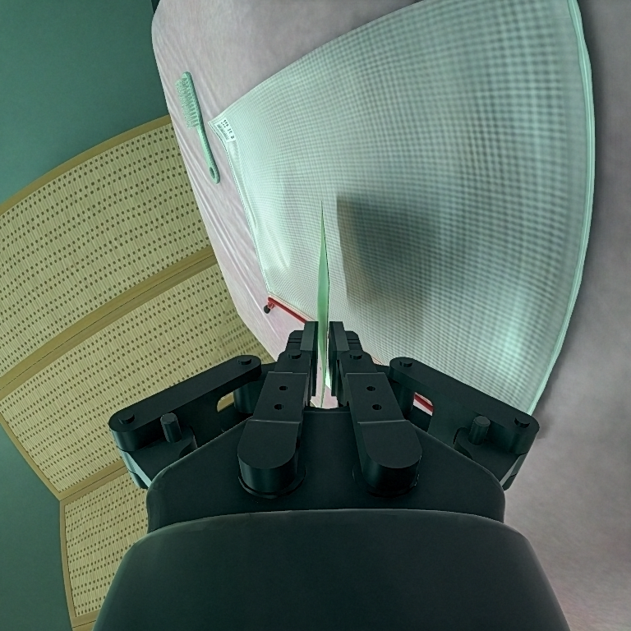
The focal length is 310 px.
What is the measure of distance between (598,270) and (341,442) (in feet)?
0.355

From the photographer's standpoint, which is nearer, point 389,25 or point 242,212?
point 389,25

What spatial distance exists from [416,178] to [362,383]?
0.099 metres

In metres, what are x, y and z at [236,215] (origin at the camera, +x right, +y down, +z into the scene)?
(-0.107, -0.135, 0.394)

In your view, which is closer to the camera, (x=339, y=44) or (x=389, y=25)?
(x=389, y=25)

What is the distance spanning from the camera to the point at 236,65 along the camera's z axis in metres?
0.200

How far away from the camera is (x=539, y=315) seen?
105 millimetres

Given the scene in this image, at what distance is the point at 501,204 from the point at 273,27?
18.4 cm

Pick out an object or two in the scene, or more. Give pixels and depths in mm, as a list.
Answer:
- green flat packet (324, 313): 146 mm
- green brush (184, 87): 289 mm

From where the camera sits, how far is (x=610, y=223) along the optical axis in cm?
6.8

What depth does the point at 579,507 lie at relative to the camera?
0.387 feet

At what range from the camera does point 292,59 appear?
5.87 inches

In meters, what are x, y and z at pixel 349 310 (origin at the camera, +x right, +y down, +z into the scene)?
(0.028, -0.004, 0.254)

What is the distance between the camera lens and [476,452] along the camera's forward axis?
0.240 ft

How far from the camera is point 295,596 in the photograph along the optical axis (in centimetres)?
1.8

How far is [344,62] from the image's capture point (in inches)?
4.58

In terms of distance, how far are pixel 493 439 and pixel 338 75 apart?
17.2 cm

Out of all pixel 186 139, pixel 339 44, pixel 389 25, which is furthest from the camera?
pixel 186 139
